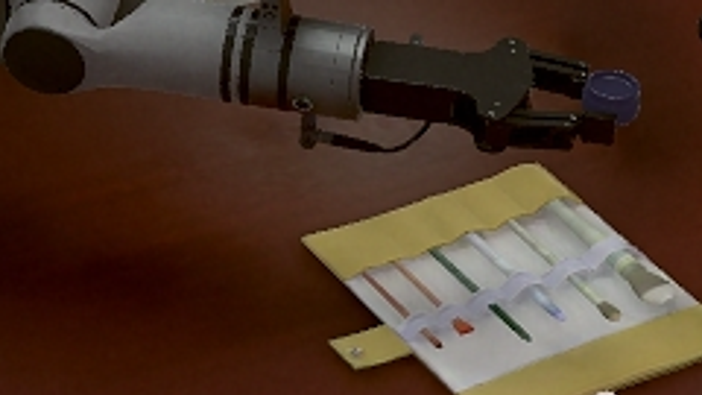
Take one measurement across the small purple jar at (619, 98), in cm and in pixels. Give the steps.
Real span: about 3.4 cm
Edge pixels: (582, 98), (640, 98)
Span in the image = 640 - 582 = 58 px
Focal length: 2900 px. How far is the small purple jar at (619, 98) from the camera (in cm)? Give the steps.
Depth = focal length * real span / span in the image = 2900 * 3.4 / 58 = 170.0 cm
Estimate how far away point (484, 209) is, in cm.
192.3
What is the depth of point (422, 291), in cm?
185.1
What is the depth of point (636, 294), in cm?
185.8
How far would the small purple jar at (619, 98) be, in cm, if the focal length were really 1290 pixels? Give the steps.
Depth = focal length * real span / span in the image = 1290 * 3.4 / 58 = 75.6 cm
